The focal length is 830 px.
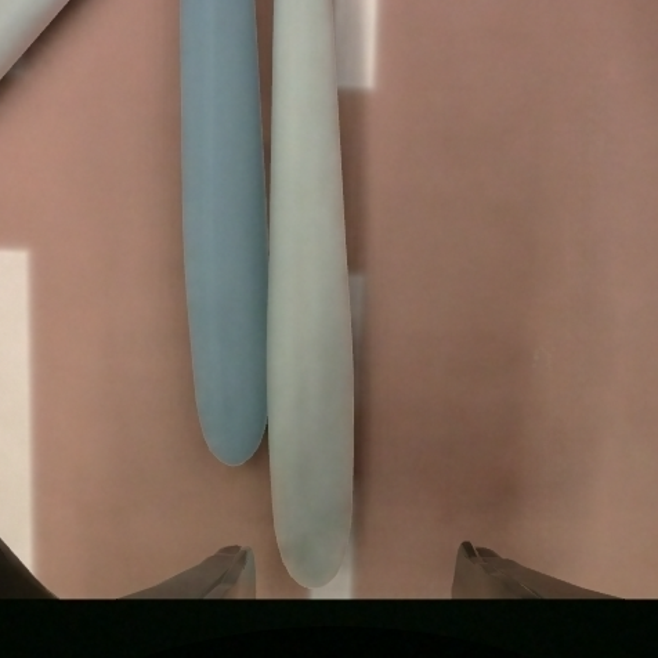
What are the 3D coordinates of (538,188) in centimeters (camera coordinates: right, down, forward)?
(3.6, -2.4, 14.3)

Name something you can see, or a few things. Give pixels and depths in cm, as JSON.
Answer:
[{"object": "light blue toothbrush", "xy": [217, 13], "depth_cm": 12.3}, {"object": "white toothbrush", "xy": [310, 549], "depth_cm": 14.5}]

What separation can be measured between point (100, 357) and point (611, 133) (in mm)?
97

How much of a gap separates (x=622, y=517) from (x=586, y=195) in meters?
0.060

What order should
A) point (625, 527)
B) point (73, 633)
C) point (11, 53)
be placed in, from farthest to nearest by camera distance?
point (625, 527), point (11, 53), point (73, 633)

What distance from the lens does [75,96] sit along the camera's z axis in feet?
0.460

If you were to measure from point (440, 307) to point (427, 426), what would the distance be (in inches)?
0.86

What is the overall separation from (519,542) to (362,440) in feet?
0.116

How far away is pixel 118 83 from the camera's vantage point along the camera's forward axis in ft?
0.459

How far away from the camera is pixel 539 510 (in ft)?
0.503

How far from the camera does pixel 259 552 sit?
155 millimetres

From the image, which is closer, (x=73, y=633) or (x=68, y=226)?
(x=73, y=633)

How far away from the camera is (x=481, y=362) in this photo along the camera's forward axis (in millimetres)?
148

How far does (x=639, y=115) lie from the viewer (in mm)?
141

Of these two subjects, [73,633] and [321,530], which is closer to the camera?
[73,633]

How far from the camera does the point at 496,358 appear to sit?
0.148m

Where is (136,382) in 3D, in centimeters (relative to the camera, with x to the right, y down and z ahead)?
(-3.4, 0.9, 14.9)

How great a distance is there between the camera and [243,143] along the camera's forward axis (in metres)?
0.130
